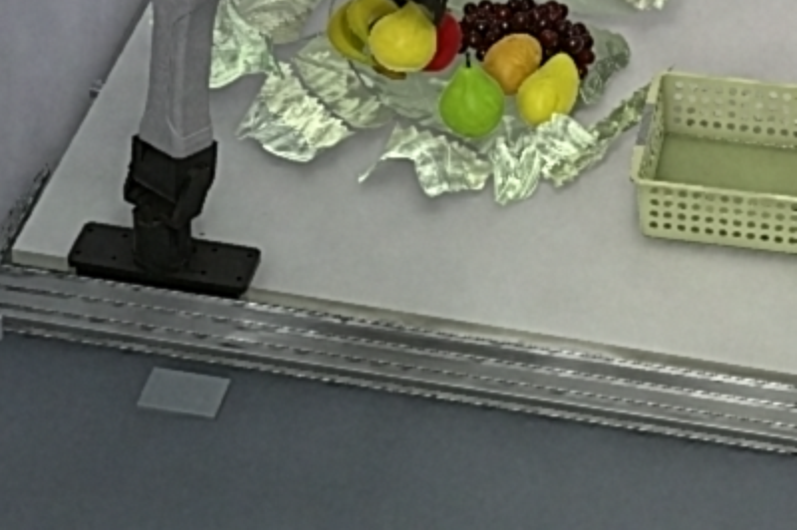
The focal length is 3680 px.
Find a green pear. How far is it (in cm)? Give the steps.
Pixel: (481, 114)
Edge pixels: (454, 133), (490, 77)
Span in pixels = √((490 - 454)² + (133 - 77)²) = 67 px
Actual span ≈ 7.5 cm
Distance = focal length · actual span / span in pixels = 3680 · 7.5 / 67 = 411.9 cm
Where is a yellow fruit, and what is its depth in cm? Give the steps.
Pixel: (395, 38)
Edge pixels: (382, 17), (428, 63)
Span in pixels = √((428 - 382)² + (63 - 17)²) = 65 px
Actual span ≈ 7.2 cm
Distance = focal length · actual span / span in pixels = 3680 · 7.2 / 65 = 407.6 cm
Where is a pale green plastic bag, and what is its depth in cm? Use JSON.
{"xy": [562, 152], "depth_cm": 404.0}
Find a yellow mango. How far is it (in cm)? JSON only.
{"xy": [542, 88], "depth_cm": 409.2}
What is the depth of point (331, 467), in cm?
370.3
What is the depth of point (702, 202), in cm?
391.4
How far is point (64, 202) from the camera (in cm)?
404.2
